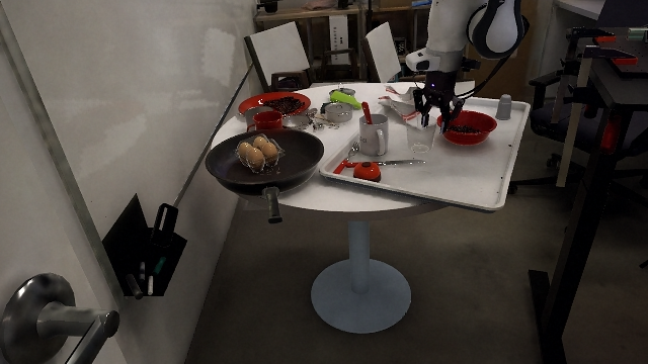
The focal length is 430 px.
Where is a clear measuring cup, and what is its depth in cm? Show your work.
Pixel: (420, 134)
Edge pixels: (407, 131), (434, 135)
Size in pixels = √((434 - 407)² + (135 - 131)²) = 27 px
Physical size ≈ 7.2 cm
Depth = focal length × physical size / size in pixels = 430 × 7.2 / 27 = 114.7 cm
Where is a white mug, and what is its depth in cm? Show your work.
Pixel: (370, 139)
Edge pixels: (374, 113), (374, 156)
Size in pixels = 156 - 113 = 43 px
Physical size ≈ 12.6 cm
Depth = focal length × physical size / size in pixels = 430 × 12.6 / 43 = 126.0 cm
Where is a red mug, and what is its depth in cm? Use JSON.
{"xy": [274, 122], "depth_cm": 125.2}
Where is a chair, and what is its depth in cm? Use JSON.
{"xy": [379, 37], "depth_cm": 246.2}
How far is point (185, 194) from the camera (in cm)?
147.0
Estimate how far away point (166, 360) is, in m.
1.25
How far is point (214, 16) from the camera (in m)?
1.91
